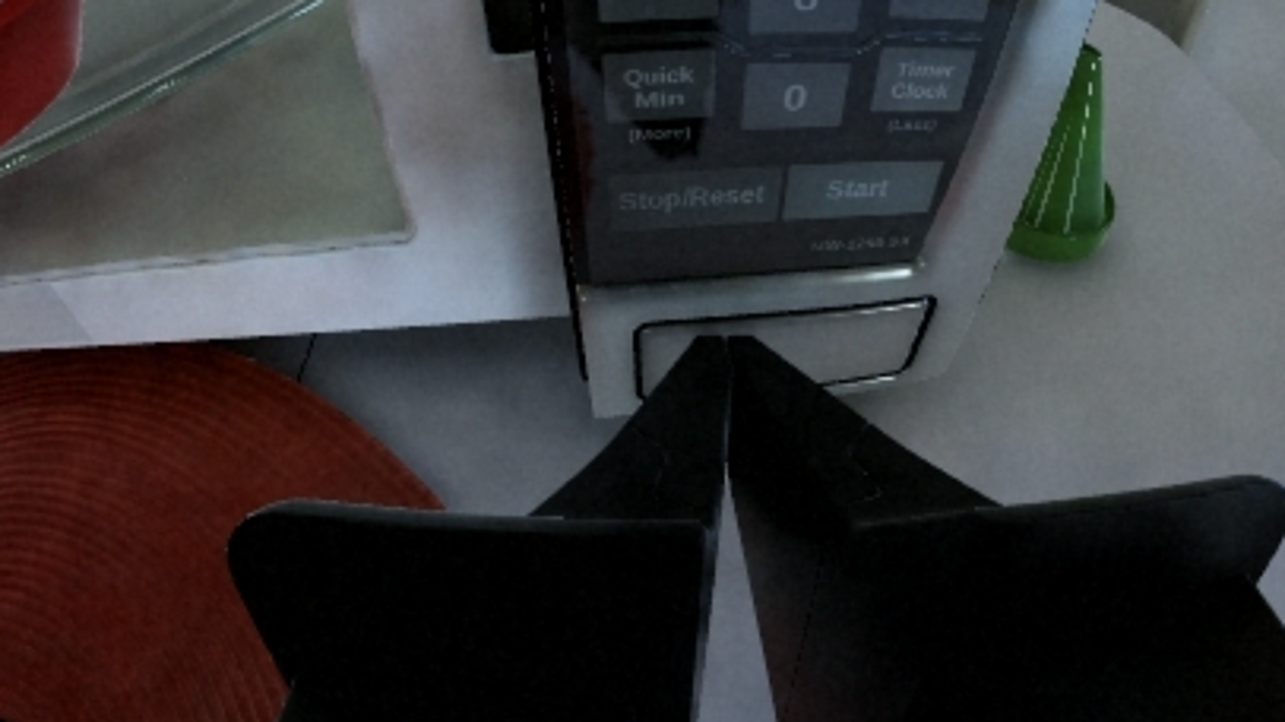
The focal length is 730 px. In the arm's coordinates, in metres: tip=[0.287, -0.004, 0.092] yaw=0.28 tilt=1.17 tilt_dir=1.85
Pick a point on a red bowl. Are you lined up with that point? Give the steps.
Red bowl: pixel (1, 58)
Where the gripper would land if it went straight down: (696, 556)
Offset right in the image ≈ -0.202 m
Offset up in the image ≈ 0.081 m
Image right, in the arm's axes = (cos(yaw), sin(yaw)) = (cos(0.28), sin(0.28)) = (0.961, 0.276)
Image up, in the arm's axes = (-sin(yaw), cos(yaw)) = (-0.276, 0.961)
Move = offset right * image right + offset up * image up = -0.202 * (0.961, 0.276) + 0.081 * (-0.276, 0.961) = (-0.216, 0.022) m
Goal = tip + move = (0.287, -0.004) + (-0.216, 0.022) = (0.071, 0.018) m
Length of the move = sqrt((-0.216)^2 + 0.022^2) = 0.217 m
Lined up (within 0.02 m)? 0.217 >= 0.02, so no
